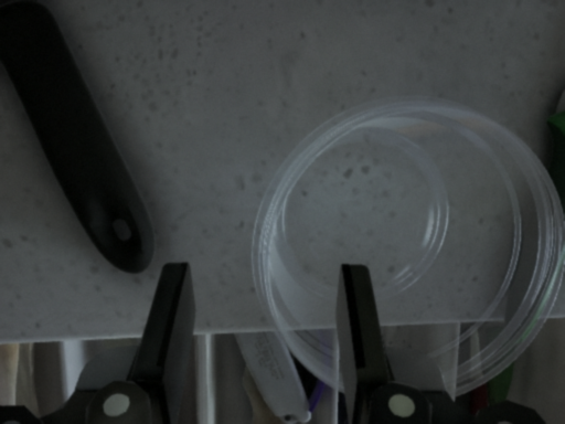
Give me the depth of the black utensil near 39,40. Use a full sentence.
The black utensil near 39,40 appears at a camera distance of 0.204 m.
How far would I have to move to get from the surface at 132,136 to the black utensil near 39,40 in a straight line? Use a full sentence.
Measured point to point, the surface at 132,136 and the black utensil near 39,40 are 0.052 m apart.
I need the actual distance from the surface at 204,102 to the surface at 523,135, not the on-screen one. Use a full sentence.
As the crow flies, the surface at 204,102 to the surface at 523,135 is 0.152 m.
What is the depth value of the surface at 132,136? Use a full sentence.
The surface at 132,136 appears at a camera distance of 0.231 m.
Depth estimate for the surface at 290,423, please. Use a full sentence.
The distance between the lens and the surface at 290,423 is 0.387 m.
What is the direct line distance between the surface at 125,22 and the surface at 145,195? Use a full sentence.
distance from the surface at 125,22 to the surface at 145,195 is roughly 0.075 m
From the surface at 290,423, how far is the surface at 36,20? Use a full sentence.
The real-world distance between the surface at 290,423 and the surface at 36,20 is approximately 0.313 m.
If I'm looking through this camera, how far away is the surface at 145,195? Use a full sentence.
From the viewpoint of this photo, the surface at 145,195 is 0.237 m away.
